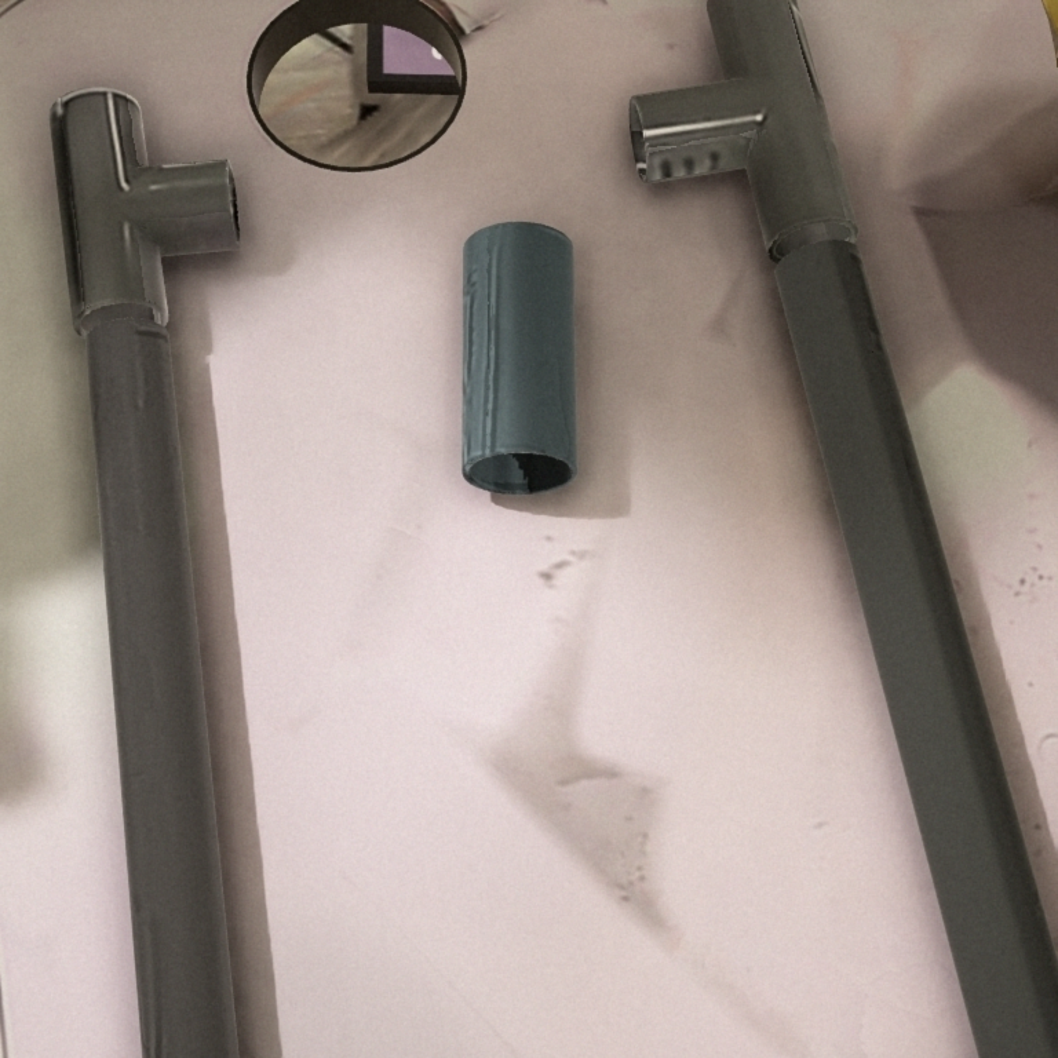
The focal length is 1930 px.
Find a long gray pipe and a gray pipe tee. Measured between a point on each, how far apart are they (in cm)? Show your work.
Long gray pipe: pixel (944, 667), depth ≈ 58.0 cm
Gray pipe tee: pixel (197, 212), depth ≈ 63.6 cm
Gap across the image ≈ 27.6 cm
Depth gap = 63.6 − 58.0 = 5.6 cm
Straight-line distance = √(gap across the image² + depth gap²) = √(27.6² + 5.6²) = 28.2 cm
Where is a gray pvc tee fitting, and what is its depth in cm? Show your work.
Pixel: (770, 42)
Edges: (635, 161), (826, 109)
Size in the image = √((826 − 635)² + (161 − 109)²) = 198 px
Physical size ≈ 6.8 cm
Depth = focal length × physical size / size in the image = 1930 × 6.8 / 198 = 66.3 cm
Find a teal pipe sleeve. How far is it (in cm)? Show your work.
Pixel: (521, 283)
Edges: (519, 222), (519, 494)
Size in the image = 494 − 222 = 272 px
Physical size ≈ 8.8 cm
Depth = focal length × physical size / size in the image = 1930 × 8.8 / 272 = 62.4 cm
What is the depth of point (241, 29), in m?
0.696
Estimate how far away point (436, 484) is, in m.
0.632
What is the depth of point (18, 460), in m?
0.634
